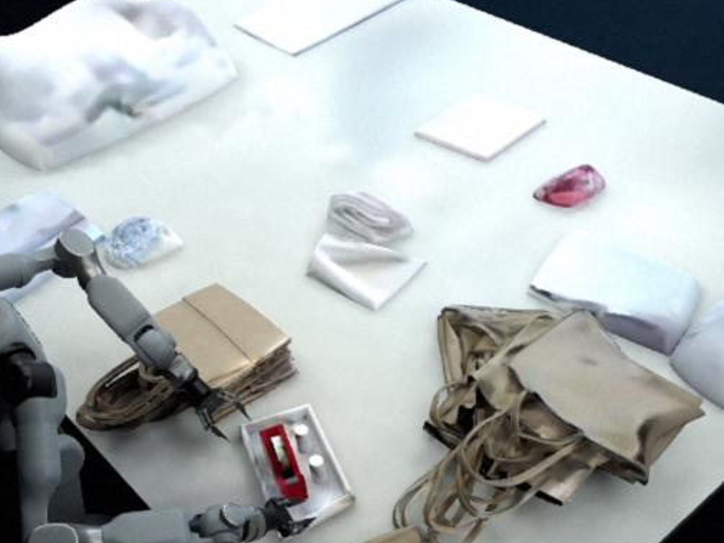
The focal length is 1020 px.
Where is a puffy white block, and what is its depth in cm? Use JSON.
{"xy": [637, 290], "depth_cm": 275.2}
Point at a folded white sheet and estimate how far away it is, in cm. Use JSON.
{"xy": [349, 262], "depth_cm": 303.4}
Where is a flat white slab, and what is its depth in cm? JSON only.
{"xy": [492, 131], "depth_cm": 339.9}
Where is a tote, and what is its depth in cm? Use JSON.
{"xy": [577, 469], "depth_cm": 228.3}
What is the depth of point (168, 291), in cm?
309.5
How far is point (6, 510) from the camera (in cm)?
355.3
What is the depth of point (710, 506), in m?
3.166
